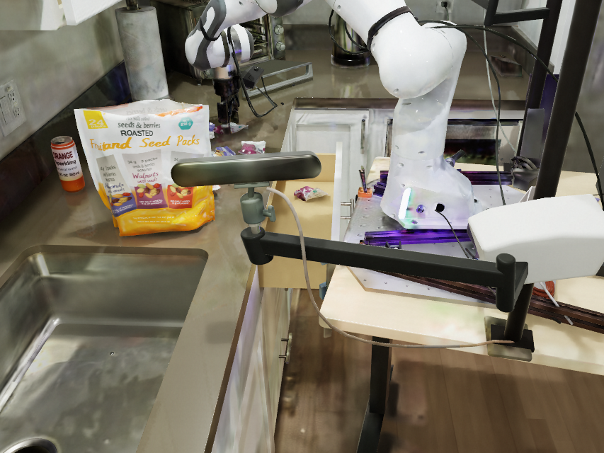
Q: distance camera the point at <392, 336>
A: 0.99 m
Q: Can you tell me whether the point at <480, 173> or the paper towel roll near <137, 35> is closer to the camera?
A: the point at <480, 173>
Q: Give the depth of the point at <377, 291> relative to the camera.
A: 1.07 m
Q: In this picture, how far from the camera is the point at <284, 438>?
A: 1.84 m
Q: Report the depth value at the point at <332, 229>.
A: 1.31 m
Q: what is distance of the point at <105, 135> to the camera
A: 1.12 m
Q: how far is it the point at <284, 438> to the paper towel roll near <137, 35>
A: 1.40 m
